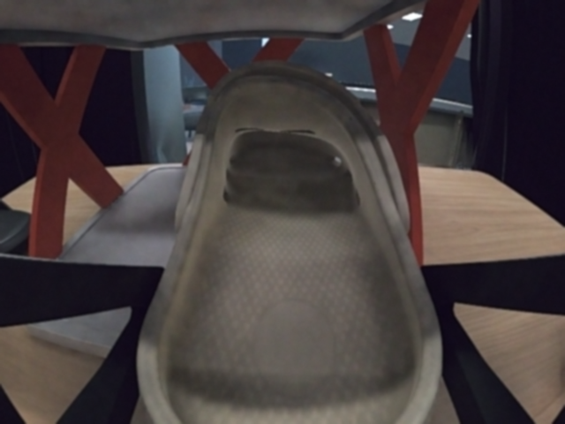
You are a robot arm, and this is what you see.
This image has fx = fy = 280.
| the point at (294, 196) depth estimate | 18.5 centimetres |
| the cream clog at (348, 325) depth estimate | 8.1 centimetres |
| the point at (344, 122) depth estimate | 11.1 centimetres |
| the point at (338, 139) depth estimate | 13.7 centimetres |
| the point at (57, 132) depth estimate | 14.4 centimetres |
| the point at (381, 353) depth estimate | 6.7 centimetres |
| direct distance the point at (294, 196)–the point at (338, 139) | 5.9 centimetres |
